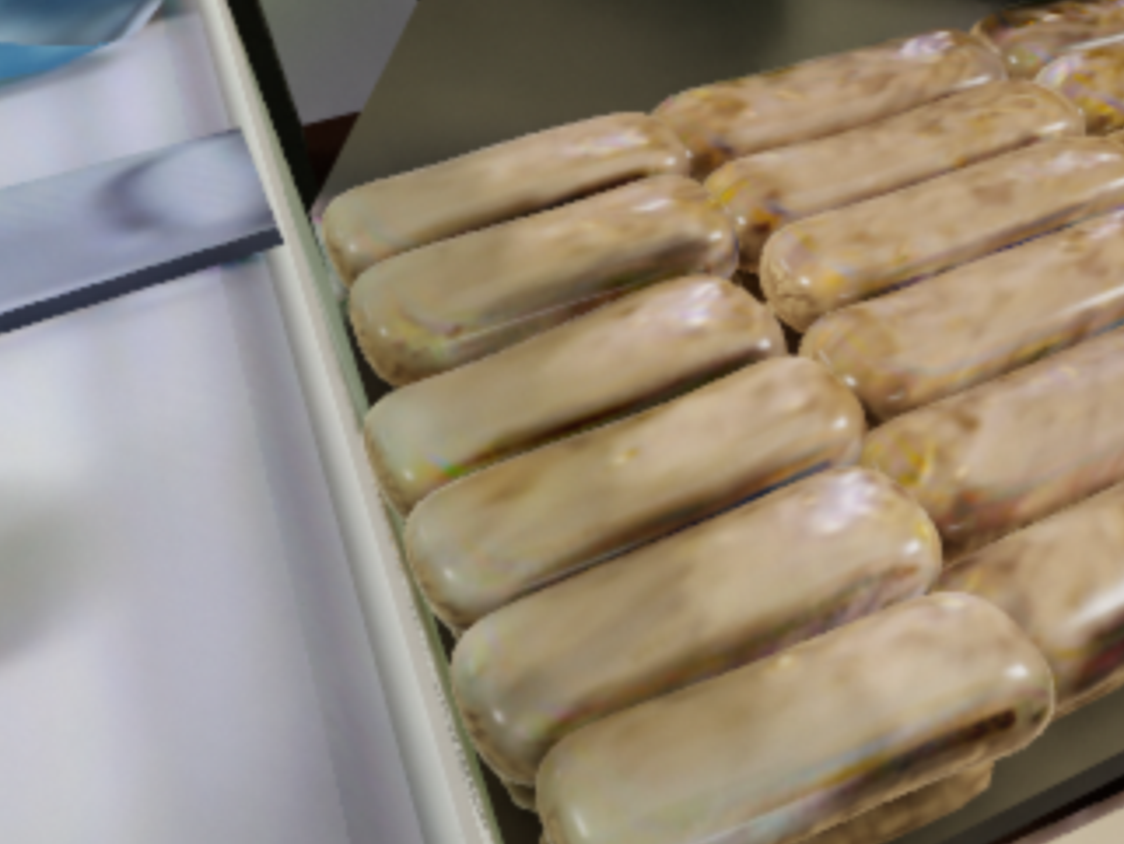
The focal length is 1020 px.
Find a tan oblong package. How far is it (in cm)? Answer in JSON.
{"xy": [656, 639], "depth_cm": 27.6}
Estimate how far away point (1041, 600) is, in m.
0.285
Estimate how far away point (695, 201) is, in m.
0.381
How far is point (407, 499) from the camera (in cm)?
32.1
